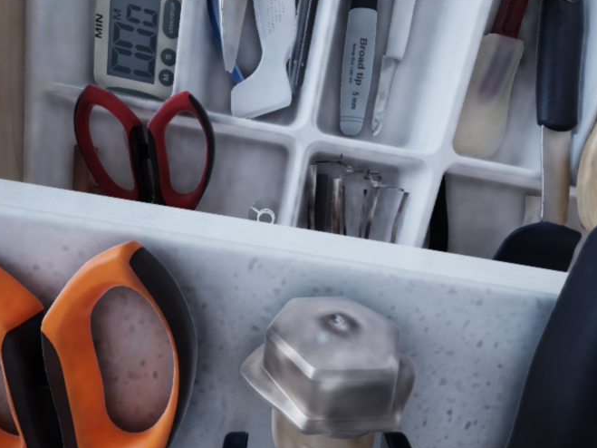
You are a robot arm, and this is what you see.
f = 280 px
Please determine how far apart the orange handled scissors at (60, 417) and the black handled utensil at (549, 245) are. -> Approx. 28.8 cm
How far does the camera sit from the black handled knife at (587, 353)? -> Approx. 9.0 cm
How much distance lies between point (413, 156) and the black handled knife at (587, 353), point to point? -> Approx. 13.8 cm
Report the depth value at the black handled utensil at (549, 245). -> Approx. 21.6 cm
